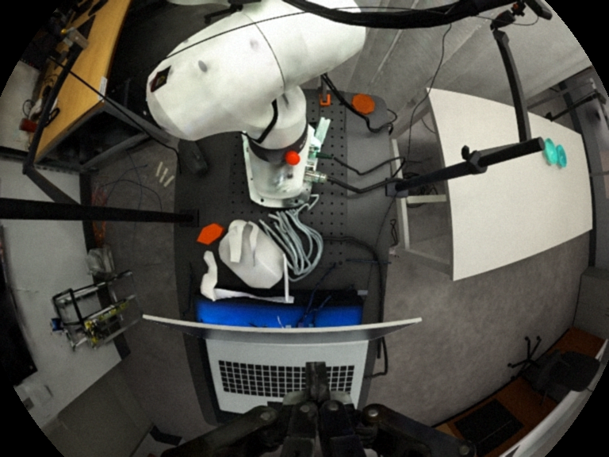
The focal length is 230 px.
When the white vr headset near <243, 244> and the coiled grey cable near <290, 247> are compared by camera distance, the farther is the coiled grey cable.
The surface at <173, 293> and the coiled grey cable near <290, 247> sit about 136.0 cm from each other.
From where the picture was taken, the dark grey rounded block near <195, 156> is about 51.3 cm away.
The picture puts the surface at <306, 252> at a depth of 57.7 cm.
